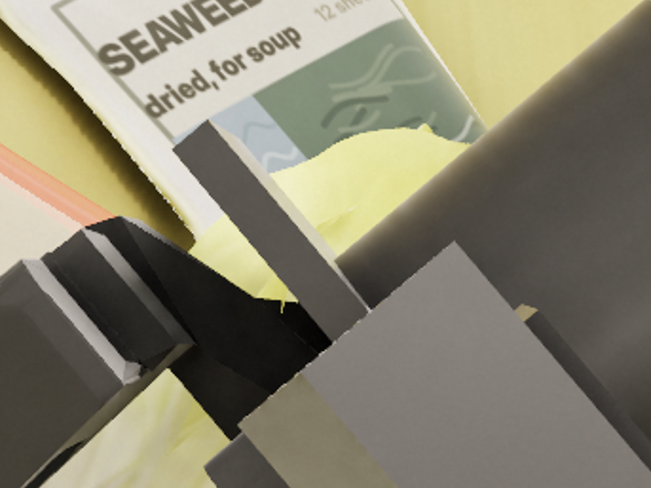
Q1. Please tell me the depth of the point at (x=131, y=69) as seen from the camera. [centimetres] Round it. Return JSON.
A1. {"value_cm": 58}

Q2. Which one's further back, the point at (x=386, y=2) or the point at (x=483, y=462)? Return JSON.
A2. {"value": "point at (x=386, y=2)"}

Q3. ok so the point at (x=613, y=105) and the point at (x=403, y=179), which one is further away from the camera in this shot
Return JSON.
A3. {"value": "point at (x=403, y=179)"}

